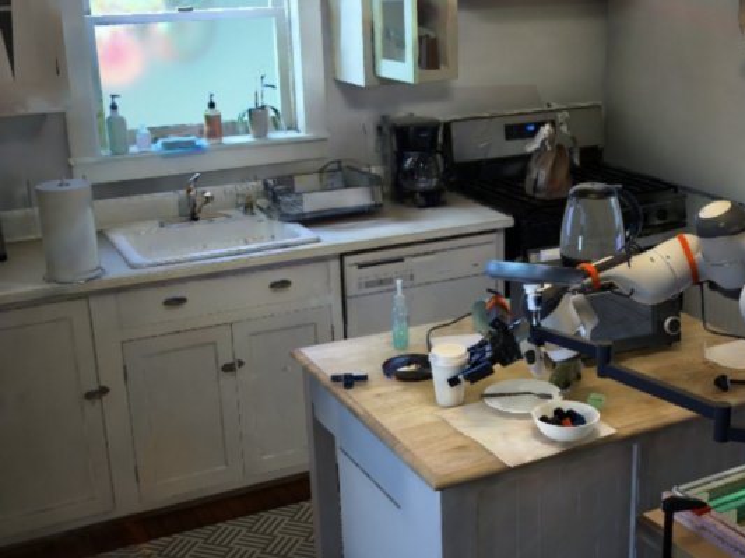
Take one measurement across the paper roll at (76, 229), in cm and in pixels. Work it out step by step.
Actual span ~ 15.8 cm
Edge pixels: (42, 235), (96, 226)
Apparent span = sqrt((96 - 42)**2 + (235 - 226)**2) = 55 px
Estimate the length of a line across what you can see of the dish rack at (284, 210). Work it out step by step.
Actual span ~ 44.2 cm
Edge pixels: (257, 203), (370, 191)
Apparent span = sqrt((370 - 257)**2 + (203 - 191)**2) = 114 px
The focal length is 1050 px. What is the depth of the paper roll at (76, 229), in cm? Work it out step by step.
Distance = focal length * actual span / apparent span = 1050 * 15.8 / 55 = 301.6 cm
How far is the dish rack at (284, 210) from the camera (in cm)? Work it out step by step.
Distance = focal length * actual span / apparent span = 1050 * 44.2 / 114 = 407.1 cm
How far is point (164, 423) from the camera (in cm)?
348.5
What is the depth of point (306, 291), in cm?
358.9
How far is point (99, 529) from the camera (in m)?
3.549
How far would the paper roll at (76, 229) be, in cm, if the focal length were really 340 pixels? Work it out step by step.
Distance = focal length * actual span / apparent span = 340 * 15.8 / 55 = 97.7 cm
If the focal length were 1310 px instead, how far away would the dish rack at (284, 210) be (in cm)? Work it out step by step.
Distance = focal length * actual span / apparent span = 1310 * 44.2 / 114 = 507.9 cm
